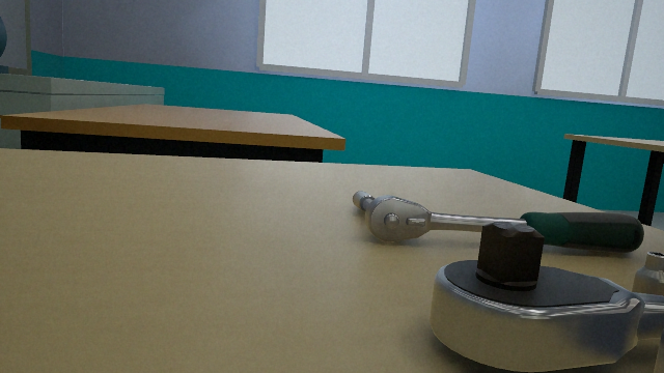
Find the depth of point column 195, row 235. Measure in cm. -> 23.7
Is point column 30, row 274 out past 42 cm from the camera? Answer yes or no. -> no
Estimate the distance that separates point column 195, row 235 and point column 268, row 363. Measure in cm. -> 12.2
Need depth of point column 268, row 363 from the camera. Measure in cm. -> 12.8
